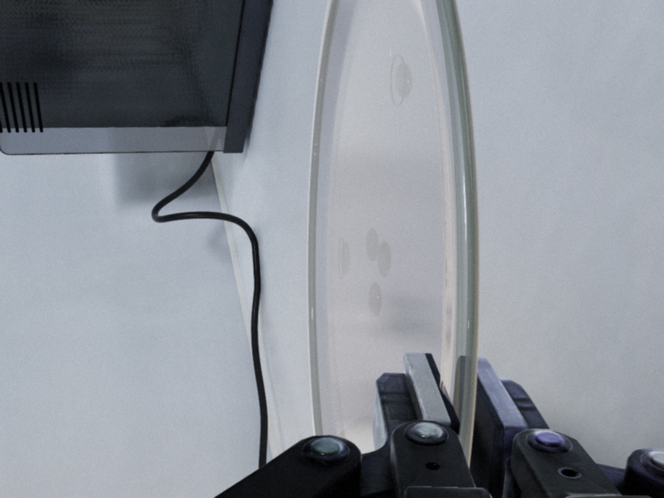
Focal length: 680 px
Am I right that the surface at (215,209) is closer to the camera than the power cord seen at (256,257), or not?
no

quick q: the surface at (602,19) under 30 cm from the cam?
yes

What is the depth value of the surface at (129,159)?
about 84.7 cm

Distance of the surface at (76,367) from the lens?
about 67.3 cm

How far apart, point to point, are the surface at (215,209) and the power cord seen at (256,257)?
about 18.3 cm

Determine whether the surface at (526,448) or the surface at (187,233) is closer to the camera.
the surface at (526,448)

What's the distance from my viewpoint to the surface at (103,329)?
about 70.3 cm

